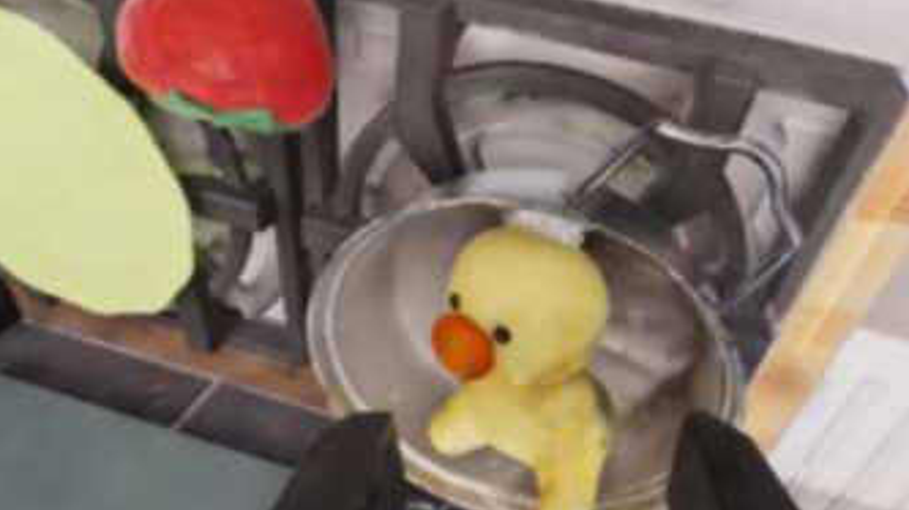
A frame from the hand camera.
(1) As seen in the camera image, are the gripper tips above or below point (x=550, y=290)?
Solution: below
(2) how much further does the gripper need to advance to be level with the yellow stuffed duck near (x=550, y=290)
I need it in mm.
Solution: about 30 millimetres
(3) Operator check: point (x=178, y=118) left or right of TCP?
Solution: left
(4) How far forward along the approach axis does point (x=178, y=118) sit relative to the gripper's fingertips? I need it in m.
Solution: about 0.098 metres
